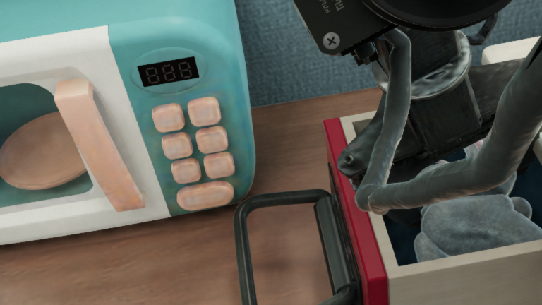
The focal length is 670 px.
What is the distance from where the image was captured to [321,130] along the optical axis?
19.56 inches

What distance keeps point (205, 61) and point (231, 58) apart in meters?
0.015

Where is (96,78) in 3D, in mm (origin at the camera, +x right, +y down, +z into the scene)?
(-95, -40, 365)

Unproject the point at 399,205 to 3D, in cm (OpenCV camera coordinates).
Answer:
(2.7, 1.1, 14.1)

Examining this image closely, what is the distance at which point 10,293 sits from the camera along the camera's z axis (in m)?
0.426

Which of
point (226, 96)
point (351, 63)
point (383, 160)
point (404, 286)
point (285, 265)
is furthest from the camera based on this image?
point (351, 63)

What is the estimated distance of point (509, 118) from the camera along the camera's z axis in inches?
3.75

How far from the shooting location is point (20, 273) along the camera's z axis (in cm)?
43.7

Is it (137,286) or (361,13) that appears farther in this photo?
(137,286)

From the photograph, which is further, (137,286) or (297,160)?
(297,160)

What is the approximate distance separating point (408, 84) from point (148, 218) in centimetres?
28.5

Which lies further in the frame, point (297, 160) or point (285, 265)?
point (297, 160)

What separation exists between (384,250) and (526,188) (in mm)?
106

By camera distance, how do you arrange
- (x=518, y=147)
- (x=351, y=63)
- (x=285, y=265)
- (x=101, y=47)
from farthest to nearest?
1. (x=351, y=63)
2. (x=285, y=265)
3. (x=101, y=47)
4. (x=518, y=147)

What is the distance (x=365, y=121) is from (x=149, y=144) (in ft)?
0.424

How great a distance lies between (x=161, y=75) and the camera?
36.6cm

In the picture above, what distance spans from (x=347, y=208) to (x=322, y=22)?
7.29 inches

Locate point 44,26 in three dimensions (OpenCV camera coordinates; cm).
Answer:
(-12.3, -6.8, 36.3)

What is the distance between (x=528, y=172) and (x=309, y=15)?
0.254 meters

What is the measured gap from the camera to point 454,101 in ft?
0.900

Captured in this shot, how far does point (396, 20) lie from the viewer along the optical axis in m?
0.146

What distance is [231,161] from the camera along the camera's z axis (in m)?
0.411

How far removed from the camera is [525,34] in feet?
1.673
